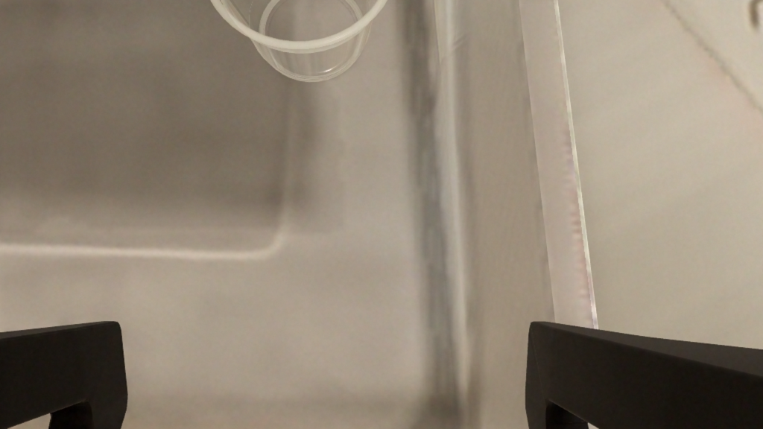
Could you tell me the side and height adjustment to line the gripper up with the point at (30, 59)? Roughly is fine. Answer: 0.09 meters left, 0.03 meters up
How far are the tips of the gripper jaws from the point at (260, 171)? Roughly is fine. Answer: 0.11 meters
Does the extended centerline of the gripper come within 0.04 meters of the point at (288, 210)? Yes or no? Answer: yes
Guess how far the point at (288, 210) is from the lens. Roughly is fine. Answer: 0.23 meters
The point at (30, 59): how far in front of the fingers, along the direction the hand points? Roughly is fine. Answer: 0.12 meters
